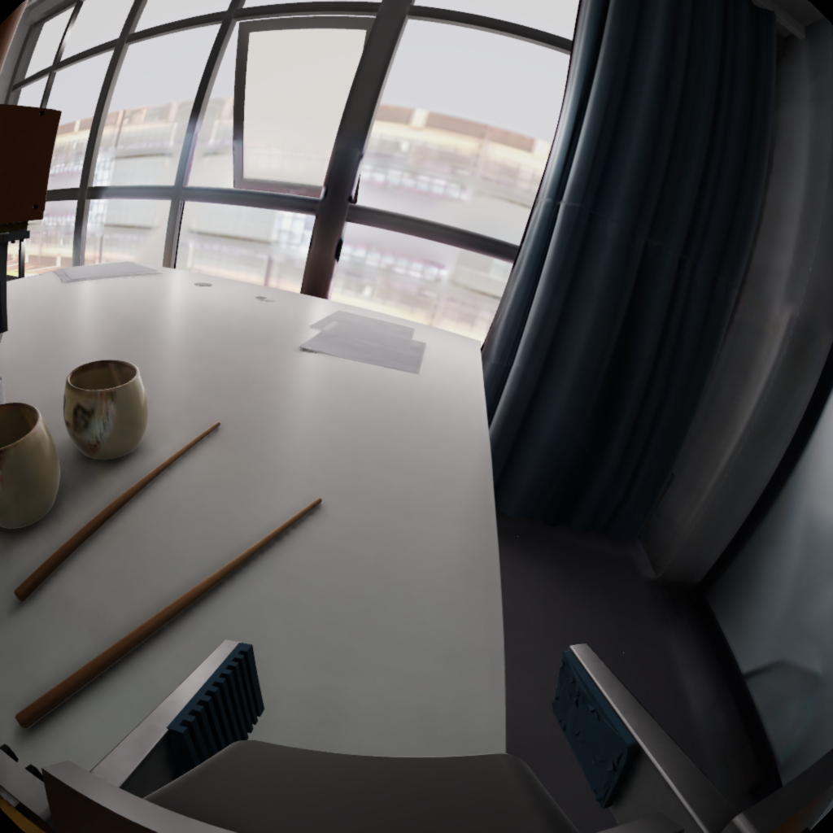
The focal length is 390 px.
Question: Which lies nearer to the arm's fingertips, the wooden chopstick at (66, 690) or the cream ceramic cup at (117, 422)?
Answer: The wooden chopstick.

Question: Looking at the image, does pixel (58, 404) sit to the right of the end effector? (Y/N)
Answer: N.

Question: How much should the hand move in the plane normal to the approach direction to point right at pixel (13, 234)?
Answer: Left: 29.0 cm, up: 20.9 cm.

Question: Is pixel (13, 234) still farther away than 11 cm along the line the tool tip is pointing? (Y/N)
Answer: N.

